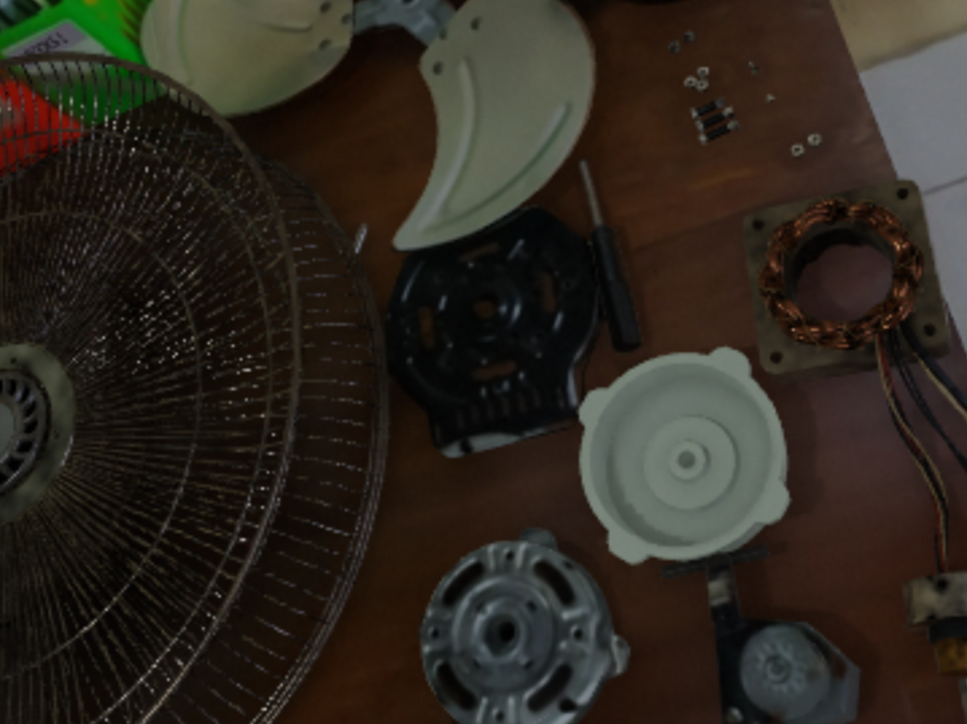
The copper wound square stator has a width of 3.8 inches.
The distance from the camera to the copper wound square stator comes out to 28.4 inches.
